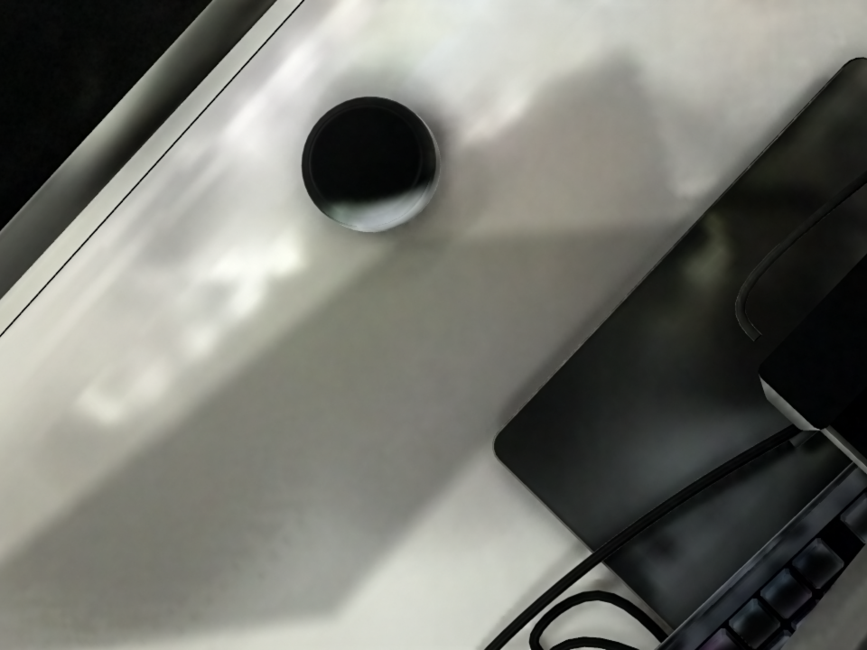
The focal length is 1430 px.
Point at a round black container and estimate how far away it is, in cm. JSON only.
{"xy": [356, 179], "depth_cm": 67.7}
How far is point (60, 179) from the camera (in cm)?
91.5
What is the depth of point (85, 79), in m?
1.489
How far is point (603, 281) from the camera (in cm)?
67.9
